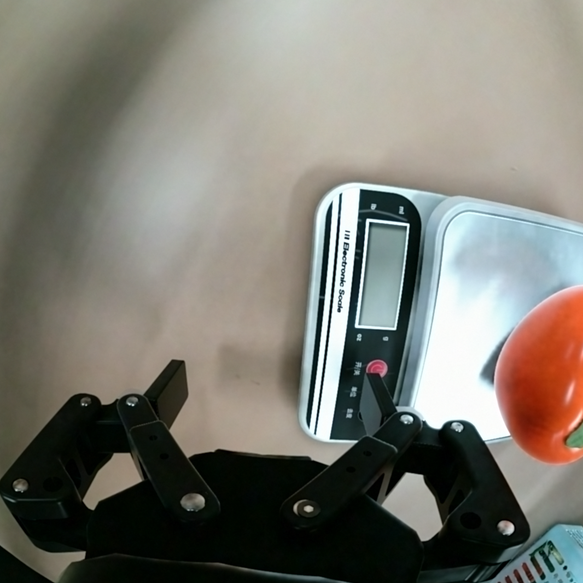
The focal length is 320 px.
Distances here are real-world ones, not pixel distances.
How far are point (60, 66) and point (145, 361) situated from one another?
0.215 metres

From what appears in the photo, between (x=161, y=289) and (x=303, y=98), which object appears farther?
(x=161, y=289)

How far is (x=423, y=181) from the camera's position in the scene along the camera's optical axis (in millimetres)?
164

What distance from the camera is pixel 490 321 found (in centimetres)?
14.2

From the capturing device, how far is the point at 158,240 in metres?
0.168

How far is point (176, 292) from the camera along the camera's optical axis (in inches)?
6.89

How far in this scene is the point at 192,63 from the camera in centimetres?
14.6

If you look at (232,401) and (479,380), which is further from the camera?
(232,401)

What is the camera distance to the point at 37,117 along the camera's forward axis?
0.479ft

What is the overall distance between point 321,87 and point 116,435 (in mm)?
193

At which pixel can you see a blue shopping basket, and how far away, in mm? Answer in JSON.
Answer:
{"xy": [522, 557], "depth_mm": 260}

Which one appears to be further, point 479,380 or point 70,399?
point 479,380

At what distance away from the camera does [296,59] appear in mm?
147

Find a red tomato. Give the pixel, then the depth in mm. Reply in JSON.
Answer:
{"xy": [571, 388], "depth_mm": 85}

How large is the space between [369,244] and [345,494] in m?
0.113

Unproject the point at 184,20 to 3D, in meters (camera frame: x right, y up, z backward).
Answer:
(-0.064, 0.167, -0.138)

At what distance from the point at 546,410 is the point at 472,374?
0.185 ft

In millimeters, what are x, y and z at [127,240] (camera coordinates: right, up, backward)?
(-96, 30, -168)

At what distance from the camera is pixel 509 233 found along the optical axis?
0.132 m
